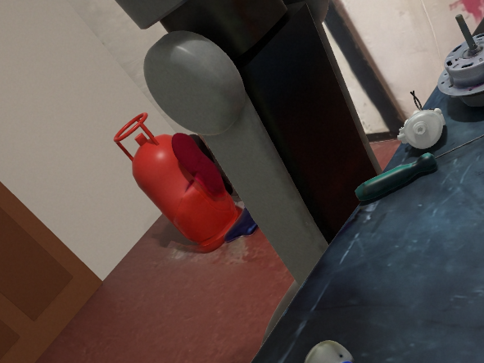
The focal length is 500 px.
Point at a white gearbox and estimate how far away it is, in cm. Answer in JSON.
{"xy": [418, 129], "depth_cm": 55.8}
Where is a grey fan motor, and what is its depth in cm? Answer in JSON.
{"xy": [478, 83], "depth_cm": 54.8}
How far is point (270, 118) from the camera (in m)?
0.663
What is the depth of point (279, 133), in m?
0.677
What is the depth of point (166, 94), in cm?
65.7
